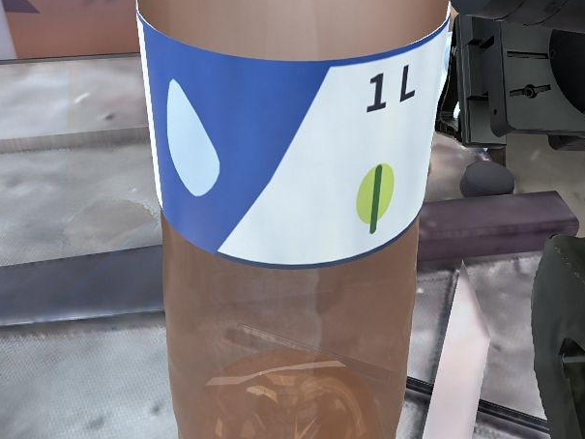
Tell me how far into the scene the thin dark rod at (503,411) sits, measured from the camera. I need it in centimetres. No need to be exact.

28 cm.

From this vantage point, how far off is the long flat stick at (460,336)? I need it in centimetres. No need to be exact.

Depth: 30 cm.

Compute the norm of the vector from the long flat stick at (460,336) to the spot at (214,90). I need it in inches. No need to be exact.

My estimate is 8 in.

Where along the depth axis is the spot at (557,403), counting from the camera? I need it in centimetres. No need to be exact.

About 9 cm.

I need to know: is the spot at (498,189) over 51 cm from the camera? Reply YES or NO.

NO

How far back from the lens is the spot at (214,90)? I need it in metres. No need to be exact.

Roughly 0.13 m.

